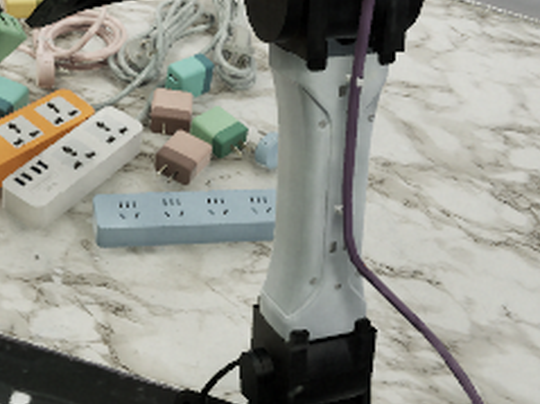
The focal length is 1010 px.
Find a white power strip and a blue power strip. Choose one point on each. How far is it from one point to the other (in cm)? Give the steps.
White power strip: at (89, 163), depth: about 95.3 cm
Blue power strip: at (118, 226), depth: about 90.9 cm
Offset across the image: about 6.9 cm
Depth offset = 95.3 - 90.9 = 4.4 cm
Total distance = sqrt(offset across the image^2 + depth offset^2) = sqrt(6.9^2 + 4.4^2) = 8.2 cm
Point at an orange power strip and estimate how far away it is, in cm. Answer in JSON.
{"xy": [21, 132], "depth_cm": 96.7}
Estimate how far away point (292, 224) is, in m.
0.649
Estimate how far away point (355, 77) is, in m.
0.585
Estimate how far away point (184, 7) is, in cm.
113.5
